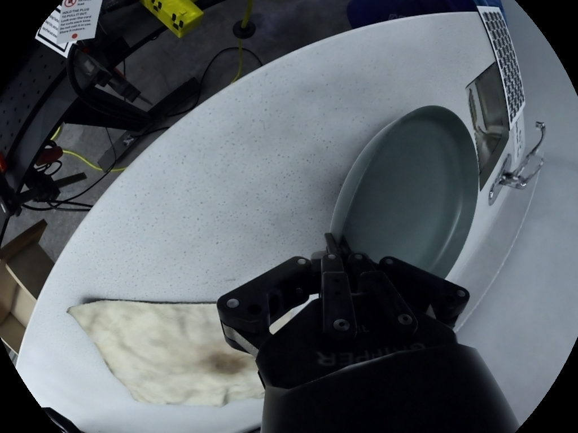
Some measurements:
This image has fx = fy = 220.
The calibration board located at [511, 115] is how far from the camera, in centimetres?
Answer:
Around 36.6 centimetres.
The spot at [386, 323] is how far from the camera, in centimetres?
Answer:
Around 7.0 centimetres.
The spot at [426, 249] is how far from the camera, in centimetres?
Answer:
Around 24.8 centimetres.
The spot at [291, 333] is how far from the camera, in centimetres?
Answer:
Around 7.3 centimetres.
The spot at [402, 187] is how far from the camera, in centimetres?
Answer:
Around 19.2 centimetres.
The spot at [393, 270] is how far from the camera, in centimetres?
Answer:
Around 10.9 centimetres.
